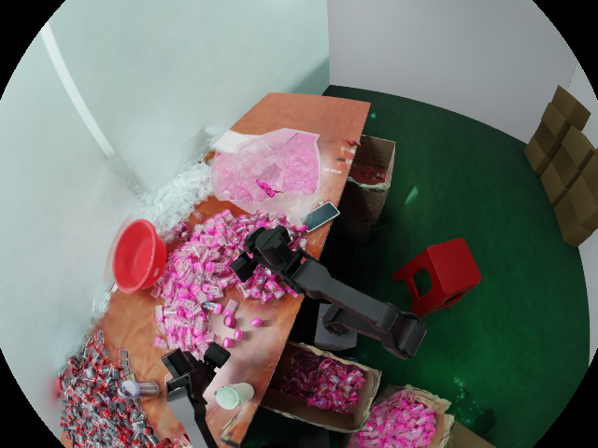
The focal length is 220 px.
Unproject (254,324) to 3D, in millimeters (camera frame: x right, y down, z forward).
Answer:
(-142, 322, 656)

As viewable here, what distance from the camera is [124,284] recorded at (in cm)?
74.5

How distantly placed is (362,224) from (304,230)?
0.70m

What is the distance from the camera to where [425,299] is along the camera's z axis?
106.6cm

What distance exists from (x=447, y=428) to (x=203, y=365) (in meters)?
1.22

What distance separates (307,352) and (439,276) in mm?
760

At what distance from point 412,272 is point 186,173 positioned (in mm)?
1436

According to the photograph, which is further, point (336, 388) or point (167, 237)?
point (167, 237)

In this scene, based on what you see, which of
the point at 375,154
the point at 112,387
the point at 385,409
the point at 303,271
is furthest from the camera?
the point at 375,154

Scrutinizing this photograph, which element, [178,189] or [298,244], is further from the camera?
[178,189]

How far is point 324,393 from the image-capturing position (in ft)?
2.61

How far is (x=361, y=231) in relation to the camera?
1516 millimetres

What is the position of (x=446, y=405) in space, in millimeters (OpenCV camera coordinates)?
(771, 952, 705)

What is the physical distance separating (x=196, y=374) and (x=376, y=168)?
5.468 feet

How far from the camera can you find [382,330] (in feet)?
1.14

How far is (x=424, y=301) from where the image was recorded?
1.07 metres

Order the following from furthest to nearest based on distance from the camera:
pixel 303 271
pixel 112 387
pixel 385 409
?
pixel 385 409 → pixel 112 387 → pixel 303 271

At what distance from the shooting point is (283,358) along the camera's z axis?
0.99 metres

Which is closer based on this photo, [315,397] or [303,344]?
[303,344]

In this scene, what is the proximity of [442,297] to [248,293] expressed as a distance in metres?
0.94

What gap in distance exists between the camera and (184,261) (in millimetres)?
805

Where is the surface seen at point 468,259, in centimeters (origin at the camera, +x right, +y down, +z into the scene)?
(94.4, 20.0, 98.1)

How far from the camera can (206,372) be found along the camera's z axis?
442 millimetres
